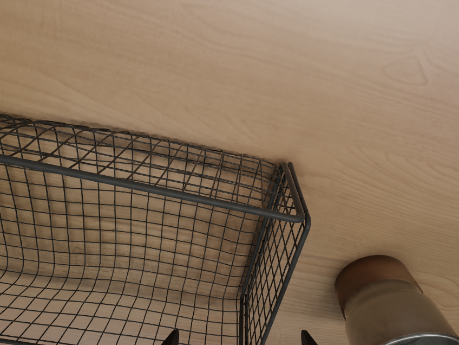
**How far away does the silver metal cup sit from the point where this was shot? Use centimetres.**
19.5

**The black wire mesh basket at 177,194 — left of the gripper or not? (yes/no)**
yes

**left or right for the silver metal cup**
right

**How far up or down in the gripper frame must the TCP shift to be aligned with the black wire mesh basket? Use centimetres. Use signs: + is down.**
-5.8

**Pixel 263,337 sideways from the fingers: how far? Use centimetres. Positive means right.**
+1.4

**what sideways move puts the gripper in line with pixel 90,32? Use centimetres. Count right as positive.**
-8.9

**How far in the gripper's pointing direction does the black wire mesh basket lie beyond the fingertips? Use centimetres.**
2.1

